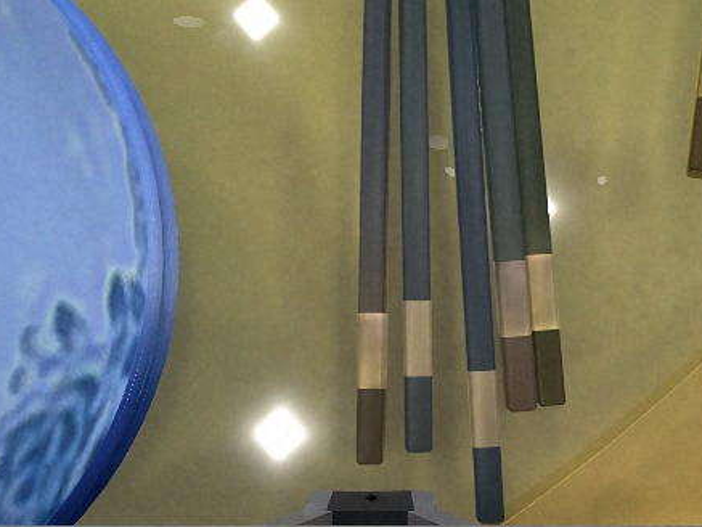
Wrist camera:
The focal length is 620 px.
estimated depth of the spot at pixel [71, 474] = 13 cm
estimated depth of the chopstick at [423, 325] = 15 cm
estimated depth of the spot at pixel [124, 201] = 13 cm
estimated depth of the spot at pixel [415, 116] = 15 cm
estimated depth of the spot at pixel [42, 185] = 14 cm
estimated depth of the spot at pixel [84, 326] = 14 cm
